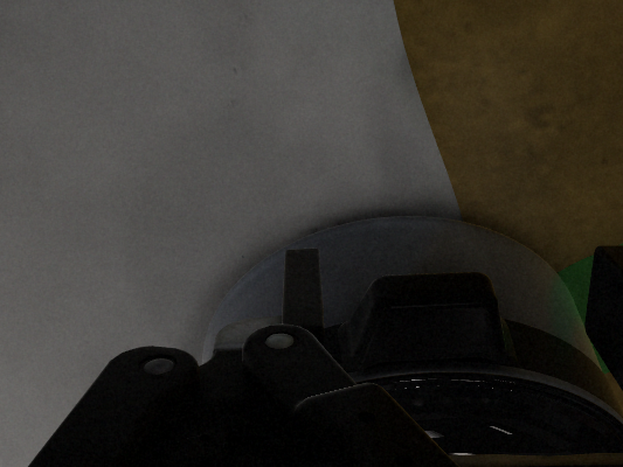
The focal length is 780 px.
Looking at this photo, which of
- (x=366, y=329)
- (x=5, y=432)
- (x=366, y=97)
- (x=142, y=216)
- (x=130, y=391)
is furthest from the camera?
(x=5, y=432)

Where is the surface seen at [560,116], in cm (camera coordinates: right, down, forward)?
(6.5, -3.0, 20.1)

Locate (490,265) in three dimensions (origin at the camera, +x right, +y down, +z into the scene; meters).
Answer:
(0.047, 0.008, 0.205)

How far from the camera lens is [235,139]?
202mm

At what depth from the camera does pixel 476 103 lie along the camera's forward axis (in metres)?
0.198

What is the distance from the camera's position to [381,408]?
0.321 ft

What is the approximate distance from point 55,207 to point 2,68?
43 mm

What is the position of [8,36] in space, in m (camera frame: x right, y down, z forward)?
(-0.070, -0.046, 0.181)

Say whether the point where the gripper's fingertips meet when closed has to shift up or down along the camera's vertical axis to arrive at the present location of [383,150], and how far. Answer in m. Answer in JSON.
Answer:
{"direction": "up", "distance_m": 0.032}

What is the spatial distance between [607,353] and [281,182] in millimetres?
95

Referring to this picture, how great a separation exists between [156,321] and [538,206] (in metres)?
0.122

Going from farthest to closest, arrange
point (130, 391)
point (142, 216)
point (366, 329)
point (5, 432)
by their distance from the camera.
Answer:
point (5, 432)
point (142, 216)
point (366, 329)
point (130, 391)

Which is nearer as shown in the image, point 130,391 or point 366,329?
point 130,391

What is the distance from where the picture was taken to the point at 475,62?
0.624 feet

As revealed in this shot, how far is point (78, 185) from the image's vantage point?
0.209 meters

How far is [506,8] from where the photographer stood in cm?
18.1

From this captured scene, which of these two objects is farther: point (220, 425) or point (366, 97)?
point (366, 97)

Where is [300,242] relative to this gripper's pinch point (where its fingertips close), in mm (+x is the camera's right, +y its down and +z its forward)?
(-34, -7, 45)

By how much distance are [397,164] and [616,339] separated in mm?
78

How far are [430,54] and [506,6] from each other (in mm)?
21

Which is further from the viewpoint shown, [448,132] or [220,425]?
[448,132]

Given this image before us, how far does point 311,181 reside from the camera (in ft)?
0.694

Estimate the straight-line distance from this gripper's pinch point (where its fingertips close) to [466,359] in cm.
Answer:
1.9

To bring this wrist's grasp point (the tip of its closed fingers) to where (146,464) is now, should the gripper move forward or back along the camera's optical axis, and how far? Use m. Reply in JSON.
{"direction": "back", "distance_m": 0.054}

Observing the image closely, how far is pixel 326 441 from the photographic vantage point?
0.307 ft

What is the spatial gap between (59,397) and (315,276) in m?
0.156

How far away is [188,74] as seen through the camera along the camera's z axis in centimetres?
18.9
